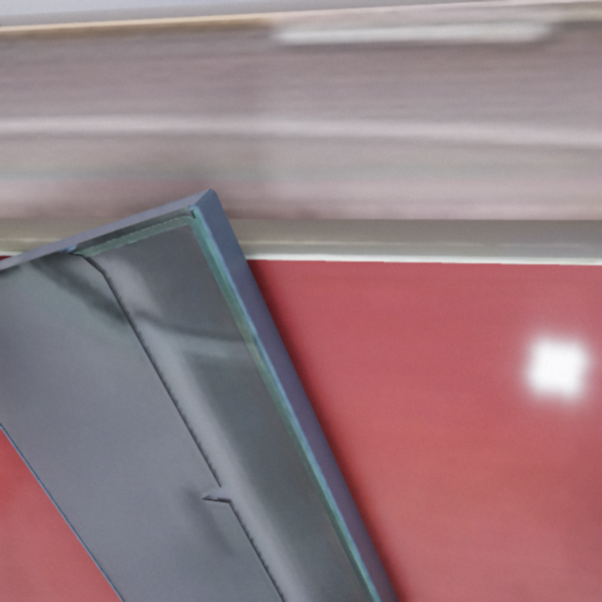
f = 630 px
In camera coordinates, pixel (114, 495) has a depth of 196mm.
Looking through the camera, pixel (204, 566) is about 204mm away.
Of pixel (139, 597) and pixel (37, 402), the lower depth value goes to pixel (37, 402).
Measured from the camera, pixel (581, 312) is 155mm away.
